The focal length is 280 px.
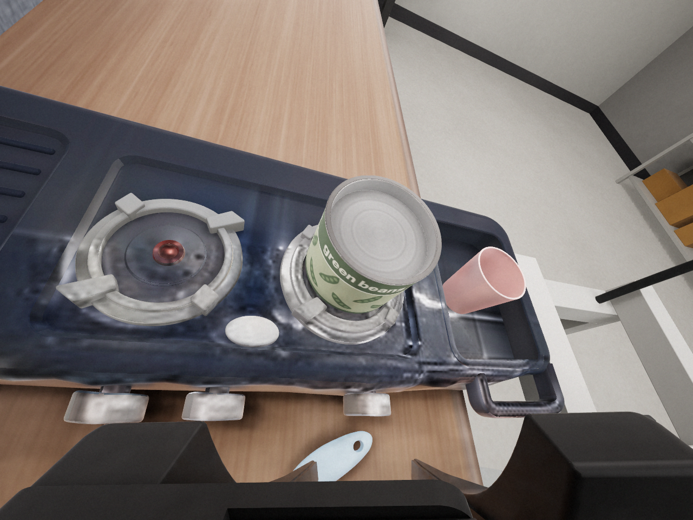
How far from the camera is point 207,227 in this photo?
17.0cm

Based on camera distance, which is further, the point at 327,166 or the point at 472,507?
the point at 327,166

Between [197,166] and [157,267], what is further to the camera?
[197,166]

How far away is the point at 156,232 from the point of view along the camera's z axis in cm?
15.6

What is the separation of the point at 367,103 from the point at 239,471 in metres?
0.410

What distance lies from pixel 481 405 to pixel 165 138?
10.73 inches

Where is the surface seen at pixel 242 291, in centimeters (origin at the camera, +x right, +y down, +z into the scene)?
(-6.0, 1.8, 16.4)

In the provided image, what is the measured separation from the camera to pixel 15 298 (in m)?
0.123

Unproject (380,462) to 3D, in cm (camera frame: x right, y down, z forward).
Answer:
(2.2, 13.2, 18.5)

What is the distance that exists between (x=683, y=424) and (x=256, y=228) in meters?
0.546

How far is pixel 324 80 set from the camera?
37.3cm

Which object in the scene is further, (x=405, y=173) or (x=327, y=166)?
(x=405, y=173)

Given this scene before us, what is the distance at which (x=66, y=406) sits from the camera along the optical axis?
0.145m

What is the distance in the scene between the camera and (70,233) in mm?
142

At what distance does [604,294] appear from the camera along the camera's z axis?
417mm

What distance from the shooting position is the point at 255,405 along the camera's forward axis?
175 millimetres

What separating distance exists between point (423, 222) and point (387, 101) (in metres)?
0.323
